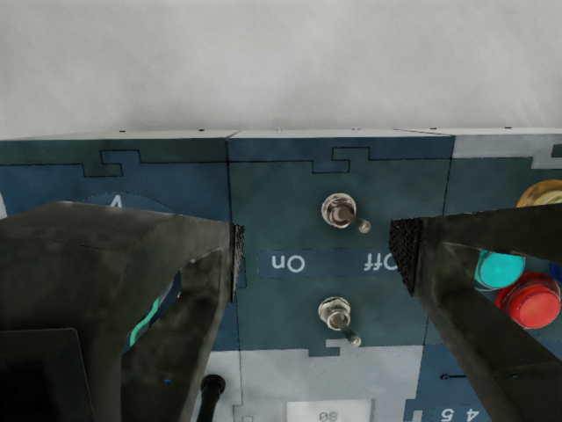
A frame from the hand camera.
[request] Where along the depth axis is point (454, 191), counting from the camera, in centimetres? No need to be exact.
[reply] ~14 cm.
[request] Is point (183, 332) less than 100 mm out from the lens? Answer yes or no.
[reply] Yes.
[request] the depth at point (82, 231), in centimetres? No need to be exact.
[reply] ~4 cm.
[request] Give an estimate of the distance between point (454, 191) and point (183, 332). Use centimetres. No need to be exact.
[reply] ~13 cm.
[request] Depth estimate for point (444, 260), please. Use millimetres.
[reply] ~84 mm.
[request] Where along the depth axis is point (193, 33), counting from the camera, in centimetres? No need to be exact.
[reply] ~20 cm.
